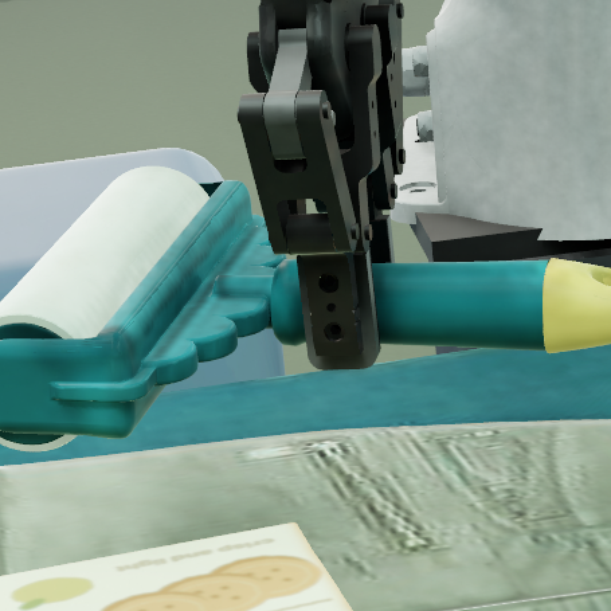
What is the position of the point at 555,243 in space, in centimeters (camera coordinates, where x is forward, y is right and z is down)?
(139.7, 10.7, -2.6)

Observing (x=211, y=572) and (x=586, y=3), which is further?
(x=586, y=3)

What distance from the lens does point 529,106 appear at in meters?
1.39

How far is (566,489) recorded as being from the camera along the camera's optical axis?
3.696ft

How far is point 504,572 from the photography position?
3.486ft

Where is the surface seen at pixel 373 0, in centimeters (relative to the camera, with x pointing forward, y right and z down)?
(102.9, 2.2, -9.6)

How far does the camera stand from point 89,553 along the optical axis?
111.0cm

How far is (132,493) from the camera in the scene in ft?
3.81

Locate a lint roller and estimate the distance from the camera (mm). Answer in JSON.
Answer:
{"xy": [114, 345], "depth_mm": 962}

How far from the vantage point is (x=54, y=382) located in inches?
38.12

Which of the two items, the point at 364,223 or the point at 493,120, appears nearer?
the point at 364,223

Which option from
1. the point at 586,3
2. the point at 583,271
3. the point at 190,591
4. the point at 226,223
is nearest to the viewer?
the point at 190,591

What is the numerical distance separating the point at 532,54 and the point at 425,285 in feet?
1.27

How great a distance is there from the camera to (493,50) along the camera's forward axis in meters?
1.40

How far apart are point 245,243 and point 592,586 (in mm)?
162

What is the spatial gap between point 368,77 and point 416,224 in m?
0.45

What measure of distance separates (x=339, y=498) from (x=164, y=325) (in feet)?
0.52

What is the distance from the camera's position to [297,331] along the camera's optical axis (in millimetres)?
1026
